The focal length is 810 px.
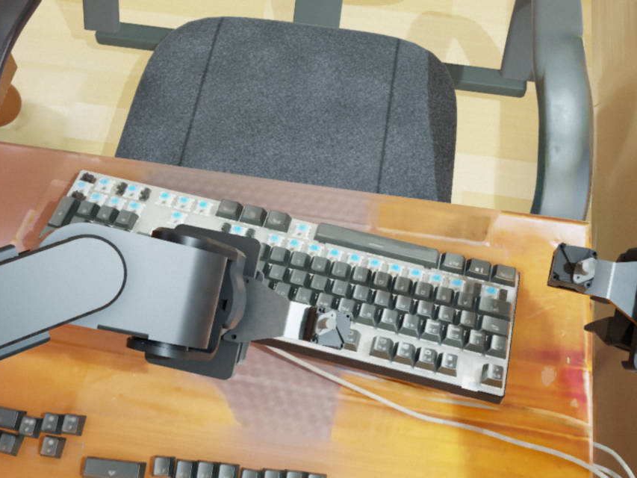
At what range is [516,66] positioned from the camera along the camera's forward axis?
116.5cm

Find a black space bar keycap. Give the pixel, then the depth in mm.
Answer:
(322, 230), 758 mm

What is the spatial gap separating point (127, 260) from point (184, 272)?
3.4cm

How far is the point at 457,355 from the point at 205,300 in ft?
0.979

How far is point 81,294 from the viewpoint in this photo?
0.436m

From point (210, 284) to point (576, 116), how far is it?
541 mm

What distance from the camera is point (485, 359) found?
702 millimetres

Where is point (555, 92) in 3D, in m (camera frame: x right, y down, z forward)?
(0.256, -0.159, 0.879)

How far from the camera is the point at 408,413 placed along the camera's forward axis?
0.708 m

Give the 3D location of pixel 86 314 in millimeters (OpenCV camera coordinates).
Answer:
(-126, 41, 438)

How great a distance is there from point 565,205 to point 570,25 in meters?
0.223

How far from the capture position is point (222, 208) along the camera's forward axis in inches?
30.21

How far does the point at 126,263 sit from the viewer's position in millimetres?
458

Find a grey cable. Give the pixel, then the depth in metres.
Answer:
(318, 370), 0.715 metres

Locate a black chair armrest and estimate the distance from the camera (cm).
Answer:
(555, 36), 91.4 cm

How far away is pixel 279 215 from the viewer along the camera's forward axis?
76.5cm

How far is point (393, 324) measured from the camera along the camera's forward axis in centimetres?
70.0

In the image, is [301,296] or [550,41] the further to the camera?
[550,41]

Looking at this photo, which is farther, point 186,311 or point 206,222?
point 206,222

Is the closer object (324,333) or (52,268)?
(52,268)
